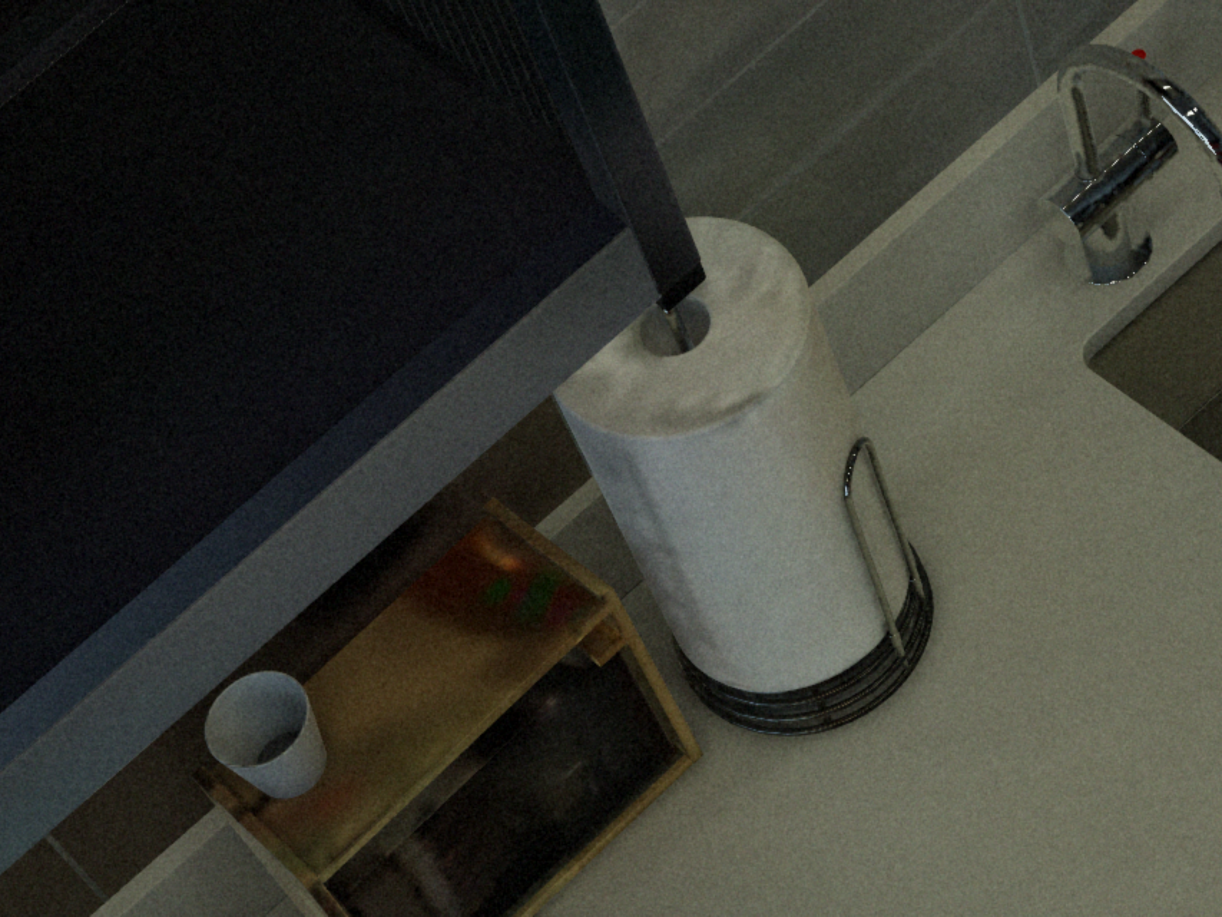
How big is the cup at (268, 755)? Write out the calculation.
Actual size ≈ 7.5 cm
Opposite edges: (242, 676), (283, 799)
Size in pixels = √((283 - 242)² + (799 - 676)²) = 130 px
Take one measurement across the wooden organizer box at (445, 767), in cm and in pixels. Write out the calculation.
Actual size ≈ 25.9 cm
Opposite edges: (296, 906), (622, 604)
Size in pixels = √((622 - 296)² + (906 - 604)²) = 444 px
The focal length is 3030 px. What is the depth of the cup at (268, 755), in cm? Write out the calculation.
Depth = focal length · actual size / size in pixels = 3030 · 7.5 / 130 = 174.8 cm
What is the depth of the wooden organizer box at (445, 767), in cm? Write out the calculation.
Depth = focal length · actual size / size in pixels = 3030 · 25.9 / 444 = 176.8 cm
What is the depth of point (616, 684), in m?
1.817
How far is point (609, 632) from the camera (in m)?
1.786
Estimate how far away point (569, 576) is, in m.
1.772
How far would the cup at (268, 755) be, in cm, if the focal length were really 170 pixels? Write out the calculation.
Depth = focal length · actual size / size in pixels = 170 · 7.5 / 130 = 9.8 cm
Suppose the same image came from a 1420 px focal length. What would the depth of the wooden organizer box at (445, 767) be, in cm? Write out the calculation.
Depth = focal length · actual size / size in pixels = 1420 · 25.9 / 444 = 82.8 cm
